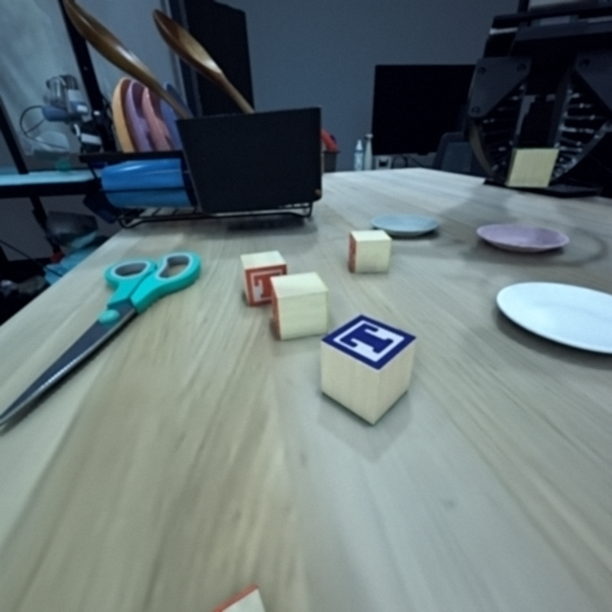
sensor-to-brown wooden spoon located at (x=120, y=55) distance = 0.30 metres
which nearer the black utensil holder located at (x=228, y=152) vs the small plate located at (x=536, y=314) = the small plate
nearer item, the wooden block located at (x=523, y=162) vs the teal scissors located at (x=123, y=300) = the teal scissors
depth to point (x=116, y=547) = 0.09 metres
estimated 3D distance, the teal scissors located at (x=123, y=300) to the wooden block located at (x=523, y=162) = 0.33 metres
